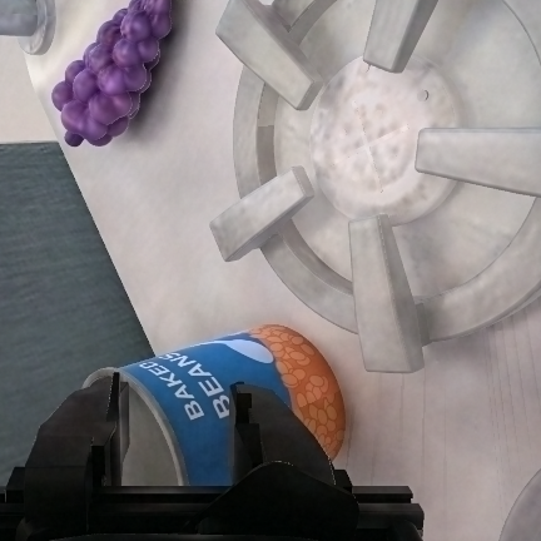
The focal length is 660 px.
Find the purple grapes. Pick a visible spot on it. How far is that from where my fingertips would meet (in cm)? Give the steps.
Where the fingertips would meet: pixel (177, 416), depth ≈ 17.9 cm
Purple grapes: pixel (98, 88), depth ≈ 28.8 cm
Ahead = object depth - fingertip depth = 28.8 - 17.9 = 10.9 cm
Right of the fingertips ≈ -3.4 cm
Down from the fingertips ≈ -12.0 cm
Distance = sqrt(ahead^2 + right^2 + down^2) = sqrt(10.9^2 + (-3.4)^2 + (-12.0)^2) = 16.6 cm
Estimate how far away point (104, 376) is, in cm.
22.4
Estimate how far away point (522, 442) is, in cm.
19.4
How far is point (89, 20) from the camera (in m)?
0.336
